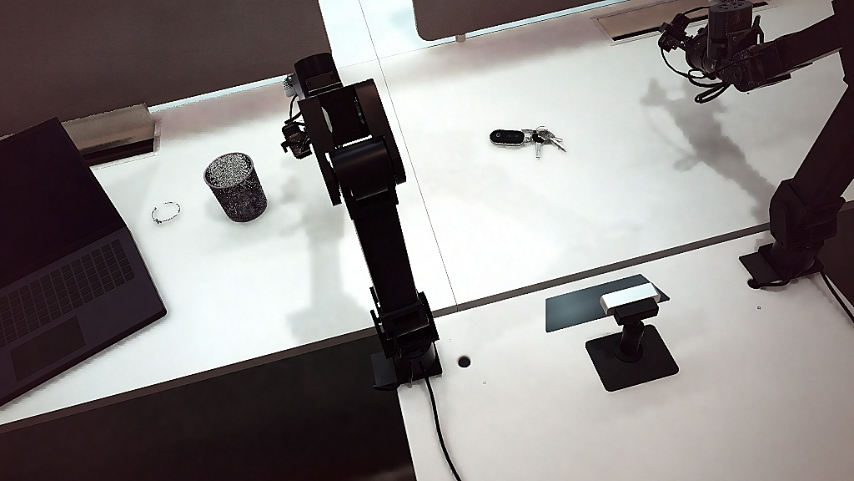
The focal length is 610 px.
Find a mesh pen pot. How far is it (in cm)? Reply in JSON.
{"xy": [252, 205], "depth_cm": 117.0}
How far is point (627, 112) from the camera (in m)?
1.224
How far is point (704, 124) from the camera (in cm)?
117.9
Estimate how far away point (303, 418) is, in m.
1.701
